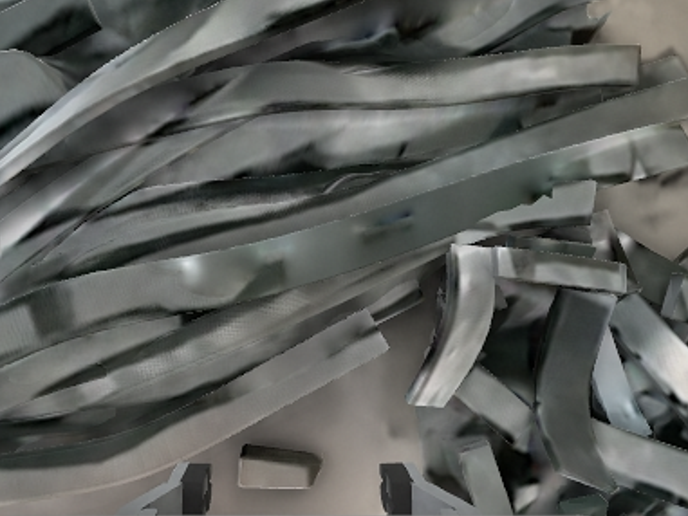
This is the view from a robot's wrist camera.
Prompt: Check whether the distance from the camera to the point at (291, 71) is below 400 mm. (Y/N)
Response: Y

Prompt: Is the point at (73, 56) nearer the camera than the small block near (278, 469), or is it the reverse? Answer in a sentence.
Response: From the camera's viewpoint, the closer of the point at (73, 56) and the small block near (278, 469) is the point at (73, 56).

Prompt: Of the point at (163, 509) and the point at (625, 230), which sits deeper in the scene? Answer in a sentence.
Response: Of the point at (163, 509) and the point at (625, 230), the one with the larger depth is the point at (625, 230).

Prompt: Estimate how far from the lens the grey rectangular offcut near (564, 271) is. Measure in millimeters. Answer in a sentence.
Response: From where the picture was taken, the grey rectangular offcut near (564, 271) is about 248 mm away.

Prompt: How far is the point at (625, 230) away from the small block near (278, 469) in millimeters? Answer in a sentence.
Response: As the crow flies, the point at (625, 230) to the small block near (278, 469) is 310 mm.

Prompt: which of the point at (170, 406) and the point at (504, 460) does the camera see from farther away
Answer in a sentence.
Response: Comparing how far the point at (170, 406) and the point at (504, 460) are from the camera, the farther is the point at (504, 460).

